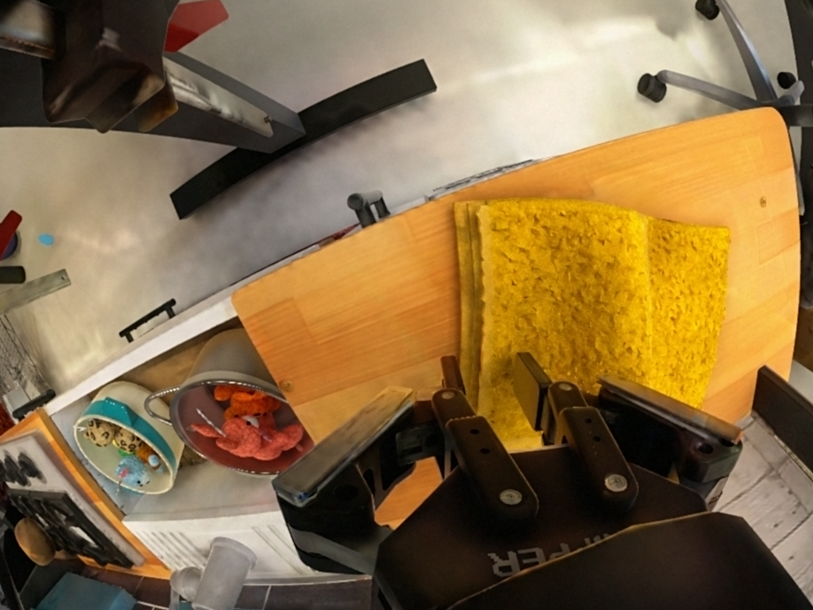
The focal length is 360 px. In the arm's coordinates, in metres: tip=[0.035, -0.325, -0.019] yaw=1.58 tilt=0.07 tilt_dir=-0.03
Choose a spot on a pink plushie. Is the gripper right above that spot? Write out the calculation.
Pink plushie: pixel (236, 434)
Spot straight below the gripper: (483, 363)
Error right in the image ≈ -0.178 m
Error up in the image ≈ -0.083 m
Image right, in the arm's axes = (cos(yaw), sin(yaw)) = (cos(1.58), sin(1.58)) = (-0.009, 1.000)
Image up, in the arm's axes = (-sin(yaw), cos(yaw)) = (-1.000, -0.009)
Move = error right · image right + error up · image up = -0.178 · (-0.009, 1.000) + (-0.083) · (-1.000, -0.009) = (0.085, -0.177) m
Target = tip + move = (0.035, -0.325) + (0.085, -0.177) = (0.120, -0.502) m
Length of the move = √(0.085² + (-0.177)²) = 0.196 m
Lined up (within 0.02 m)? 0.196 ≥ 0.02, so no
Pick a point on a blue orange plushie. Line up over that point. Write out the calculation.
Blue orange plushie: pixel (132, 471)
Spot straight below the gripper: (483, 363)
Error right in the image ≈ -0.330 m
Error up in the image ≈ -0.144 m
Image right, in the arm's axes = (cos(yaw), sin(yaw)) = (cos(1.58), sin(1.58)) = (-0.009, 1.000)
Image up, in the arm's axes = (-sin(yaw), cos(yaw)) = (-1.000, -0.009)
Move = error right · image right + error up · image up = -0.330 · (-0.009, 1.000) + (-0.144) · (-1.000, -0.009) = (0.147, -0.329) m
Target = tip + move = (0.035, -0.325) + (0.147, -0.329) = (0.182, -0.654) m
Length of the move = √(0.147² + (-0.329)²) = 0.360 m
Lined up before the move (within 0.02 m)? 0.360 ≥ 0.02, so no
